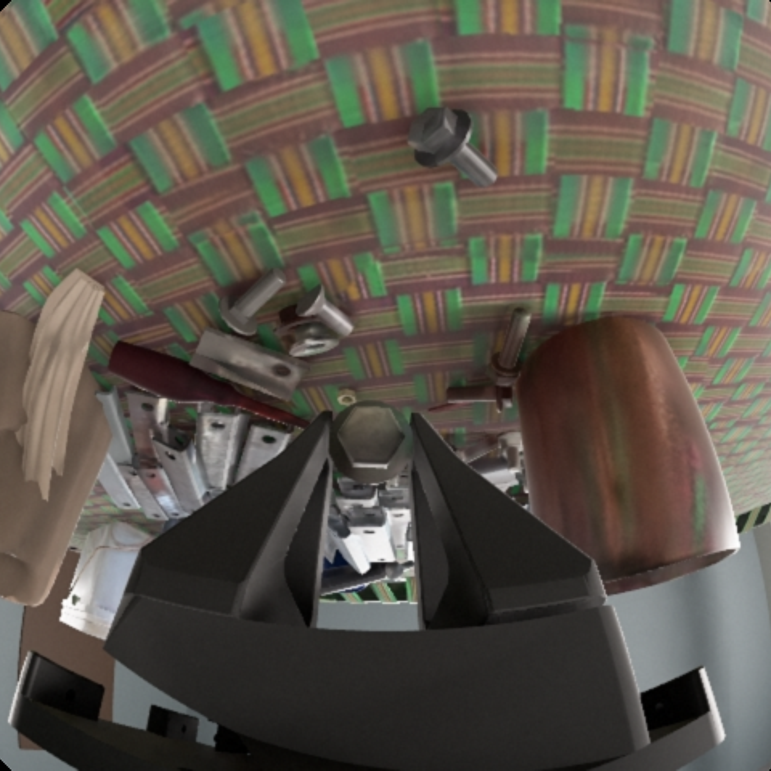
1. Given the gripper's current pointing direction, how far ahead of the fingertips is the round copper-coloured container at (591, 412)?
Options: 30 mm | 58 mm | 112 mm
30 mm
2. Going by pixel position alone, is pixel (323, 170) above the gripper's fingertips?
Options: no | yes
yes
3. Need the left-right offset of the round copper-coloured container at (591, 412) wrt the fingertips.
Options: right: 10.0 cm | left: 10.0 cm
right: 10.0 cm
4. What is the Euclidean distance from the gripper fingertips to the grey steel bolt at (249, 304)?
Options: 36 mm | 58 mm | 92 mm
92 mm
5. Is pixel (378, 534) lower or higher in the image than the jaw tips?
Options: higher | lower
lower
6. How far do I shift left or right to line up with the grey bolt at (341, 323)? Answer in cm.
Left: 1.7 cm
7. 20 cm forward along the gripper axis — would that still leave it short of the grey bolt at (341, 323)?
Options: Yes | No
No
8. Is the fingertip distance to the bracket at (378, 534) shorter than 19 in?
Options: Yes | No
Yes
